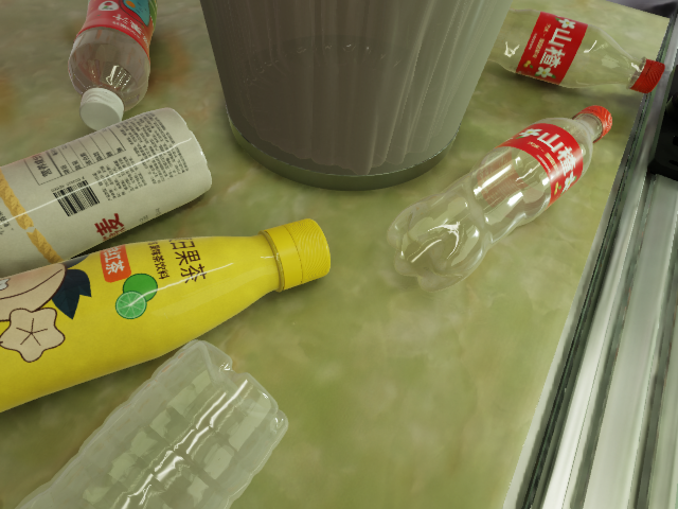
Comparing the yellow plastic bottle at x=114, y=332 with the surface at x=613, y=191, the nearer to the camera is the yellow plastic bottle at x=114, y=332.
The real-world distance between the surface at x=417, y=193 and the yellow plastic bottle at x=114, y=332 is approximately 24.2 cm.
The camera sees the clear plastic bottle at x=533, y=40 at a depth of 42.4 cm.
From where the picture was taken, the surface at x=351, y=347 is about 26.9 cm away.
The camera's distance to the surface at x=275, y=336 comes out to 27.0 cm.
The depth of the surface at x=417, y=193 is 35.2 cm.
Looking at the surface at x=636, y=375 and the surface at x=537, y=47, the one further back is the surface at x=537, y=47.
